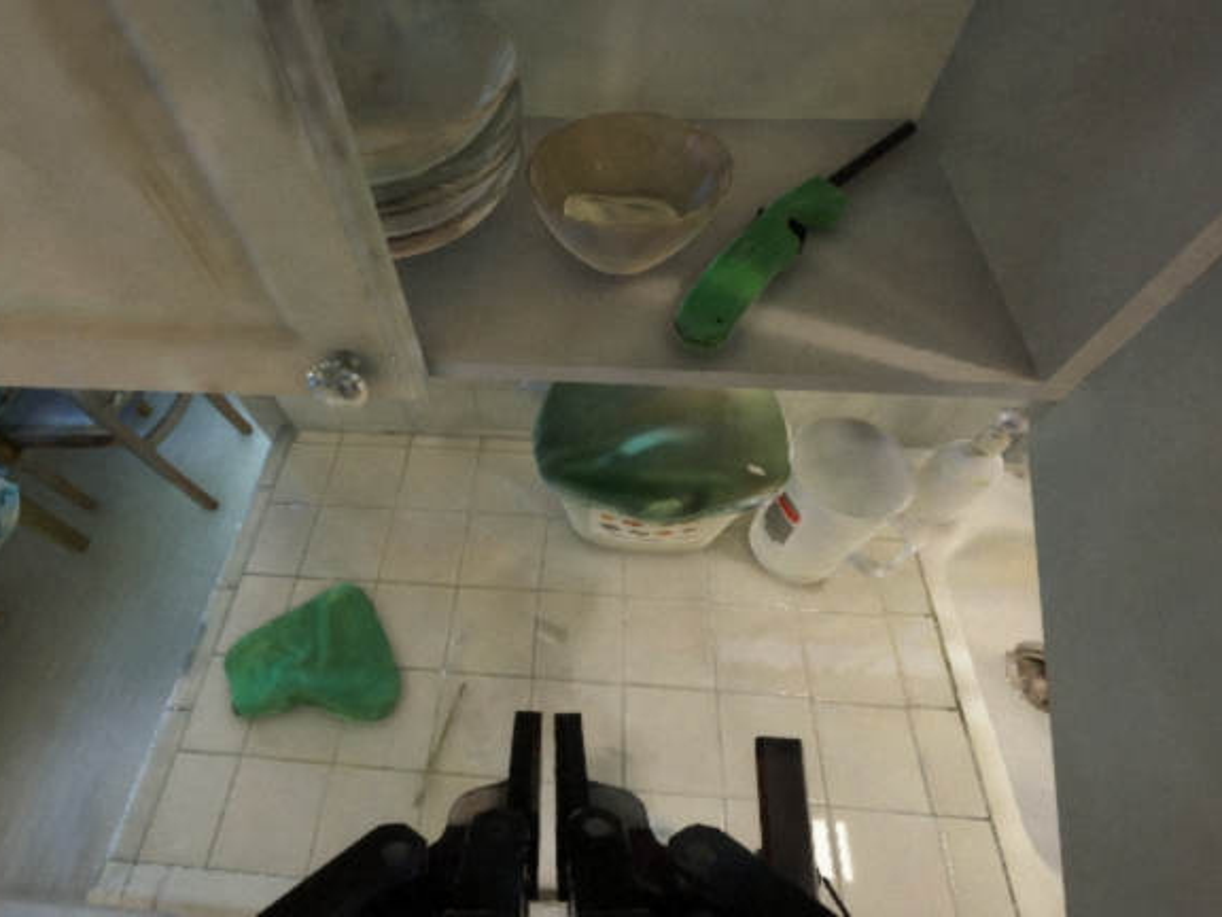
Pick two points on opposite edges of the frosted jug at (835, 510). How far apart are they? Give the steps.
True size ≈ 17.2 cm
Edges: (827, 418), (840, 562)
Apparent size = √((840 - 827)² + (562 - 418)²) = 145 px
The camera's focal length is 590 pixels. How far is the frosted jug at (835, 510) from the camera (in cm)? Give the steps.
Depth = focal length · true size / apparent size = 590 · 17.2 / 145 = 70.0 cm
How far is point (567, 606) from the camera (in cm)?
78.7
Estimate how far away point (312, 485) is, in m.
0.902
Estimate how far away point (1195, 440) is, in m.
0.231
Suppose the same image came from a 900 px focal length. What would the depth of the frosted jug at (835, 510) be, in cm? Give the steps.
Depth = focal length · true size / apparent size = 900 · 17.2 / 145 = 106.8 cm
